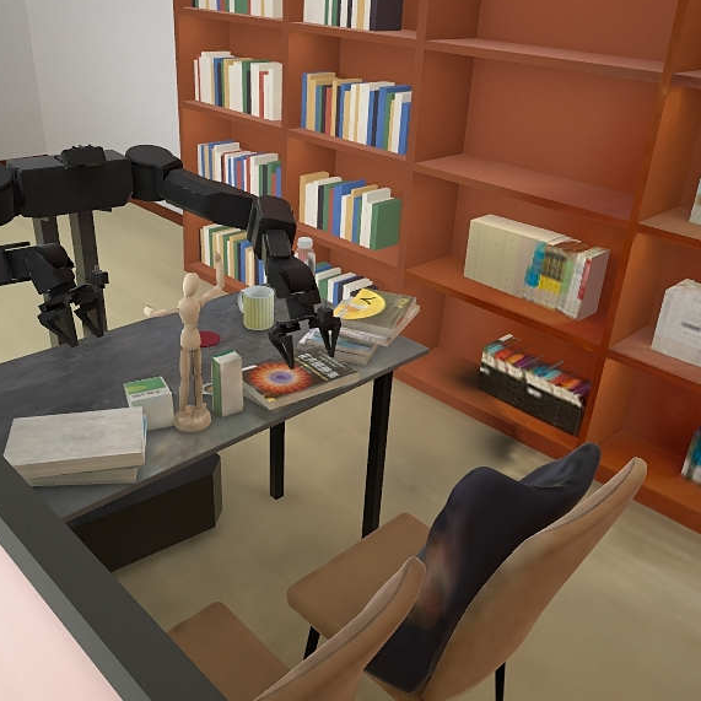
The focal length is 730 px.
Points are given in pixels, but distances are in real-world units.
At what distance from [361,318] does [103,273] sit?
61.3cm

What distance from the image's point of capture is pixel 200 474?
217.4 cm

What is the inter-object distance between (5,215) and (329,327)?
31.14 inches

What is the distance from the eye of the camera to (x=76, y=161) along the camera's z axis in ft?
5.393

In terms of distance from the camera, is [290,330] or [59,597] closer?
[59,597]

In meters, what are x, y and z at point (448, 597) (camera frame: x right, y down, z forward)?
(0.161, 0.404, 1.193)

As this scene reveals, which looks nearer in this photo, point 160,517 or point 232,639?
point 232,639

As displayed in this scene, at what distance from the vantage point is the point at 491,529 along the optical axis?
1.197 meters

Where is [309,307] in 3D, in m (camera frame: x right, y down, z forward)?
(-0.085, -0.090, 1.527)

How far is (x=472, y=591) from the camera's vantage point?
3.990 ft

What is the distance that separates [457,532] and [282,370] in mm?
613

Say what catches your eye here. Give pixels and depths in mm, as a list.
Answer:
- chair [502, 625]: 1224 mm
- white book [31, 438]: 1305 mm

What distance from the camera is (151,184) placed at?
72.63 inches

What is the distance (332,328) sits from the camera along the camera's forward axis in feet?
5.129

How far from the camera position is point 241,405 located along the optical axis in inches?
61.43

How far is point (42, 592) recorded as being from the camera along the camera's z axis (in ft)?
1.910

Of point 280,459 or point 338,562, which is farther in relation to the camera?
point 280,459

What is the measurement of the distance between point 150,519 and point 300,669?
136.7cm
